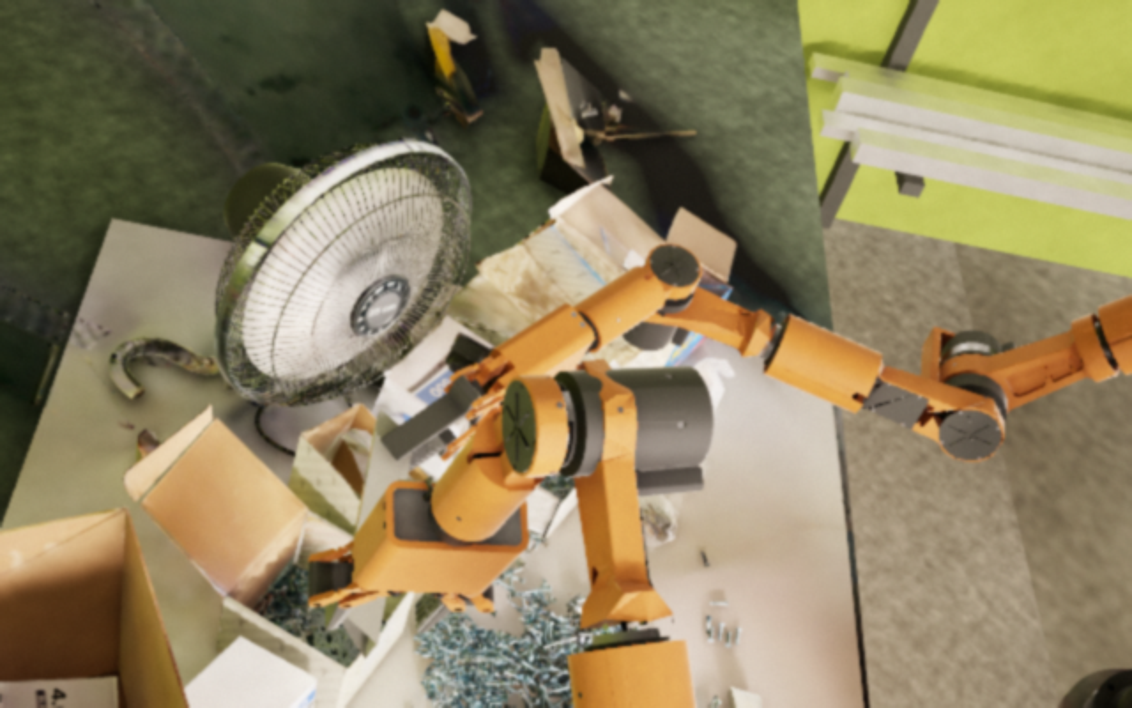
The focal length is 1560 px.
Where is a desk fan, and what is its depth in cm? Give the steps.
Location: (359, 255)
Endpoints: (235, 391), (417, 141)
Span in pixels = √((417 - 235)² + (391 - 141)²) = 309 px
Physical span ≈ 29.4 cm
Depth = focal length × physical span / span in pixels = 1560 × 29.4 / 309 = 148.4 cm
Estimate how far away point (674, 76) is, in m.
2.265
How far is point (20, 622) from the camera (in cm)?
129.0
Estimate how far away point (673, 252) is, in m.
1.383
